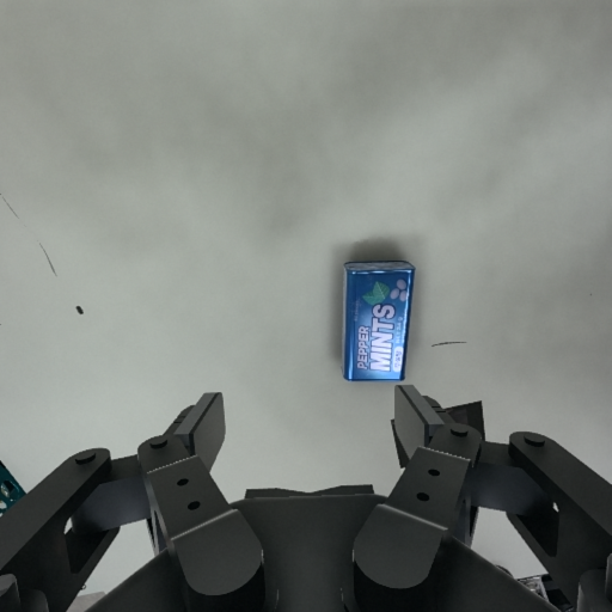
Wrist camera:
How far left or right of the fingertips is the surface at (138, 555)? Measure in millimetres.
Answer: left: 159 mm
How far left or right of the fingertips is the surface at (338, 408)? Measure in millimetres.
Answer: right: 24 mm
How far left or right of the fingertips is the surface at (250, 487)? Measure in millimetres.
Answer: left: 49 mm
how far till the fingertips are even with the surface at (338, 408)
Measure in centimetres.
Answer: roughly 10.8 cm
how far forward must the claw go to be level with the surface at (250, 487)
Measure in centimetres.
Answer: roughly 12.4 cm
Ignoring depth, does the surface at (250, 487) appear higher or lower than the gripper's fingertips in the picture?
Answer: lower
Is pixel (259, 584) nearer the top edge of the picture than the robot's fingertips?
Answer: no
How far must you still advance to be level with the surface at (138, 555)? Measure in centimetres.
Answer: roughly 14.0 cm
